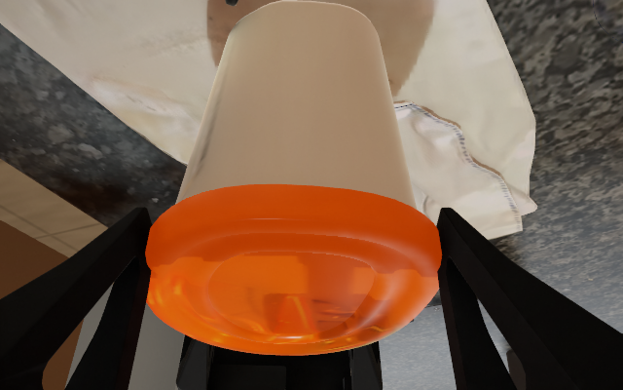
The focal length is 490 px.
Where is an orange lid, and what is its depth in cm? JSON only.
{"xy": [293, 264], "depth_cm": 15.0}
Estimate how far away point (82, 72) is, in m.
0.268
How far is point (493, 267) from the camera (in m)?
0.108
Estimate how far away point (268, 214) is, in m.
0.121
